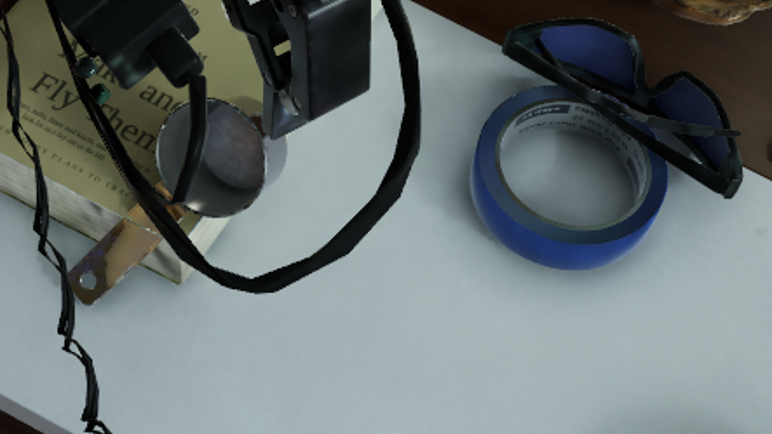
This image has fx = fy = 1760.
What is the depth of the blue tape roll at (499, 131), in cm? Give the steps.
True size ≈ 9.4 cm
Opposite edges: (483, 127), (640, 243)
Size in the image = sqrt((640 - 483)^2 + (243 - 127)^2) = 195 px
Depth = focal length * true size / size in the image = 1760 * 9.4 / 195 = 84.8 cm
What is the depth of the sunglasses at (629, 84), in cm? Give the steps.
True size ≈ 12.3 cm
Opposite edges: (534, 22), (740, 157)
Size in the image = sqrt((740 - 534)^2 + (157 - 22)^2) = 246 px
Depth = focal length * true size / size in the image = 1760 * 12.3 / 246 = 88.0 cm
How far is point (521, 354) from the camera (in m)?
0.818
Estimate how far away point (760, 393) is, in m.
0.828
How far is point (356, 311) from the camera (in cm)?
81.6
